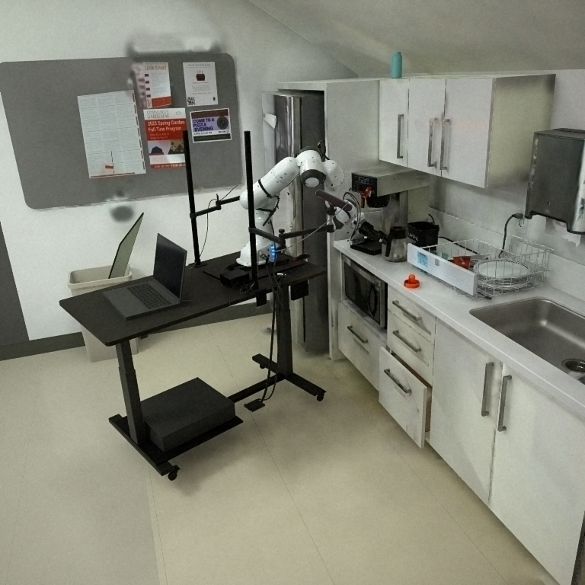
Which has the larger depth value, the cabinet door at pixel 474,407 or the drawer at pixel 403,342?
the drawer

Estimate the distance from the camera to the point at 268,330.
4.31 m

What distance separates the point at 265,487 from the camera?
2.68 m

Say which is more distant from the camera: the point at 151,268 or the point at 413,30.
the point at 151,268

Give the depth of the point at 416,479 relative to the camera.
2.68 m

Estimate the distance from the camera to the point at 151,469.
2.84 m

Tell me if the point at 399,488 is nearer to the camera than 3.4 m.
yes

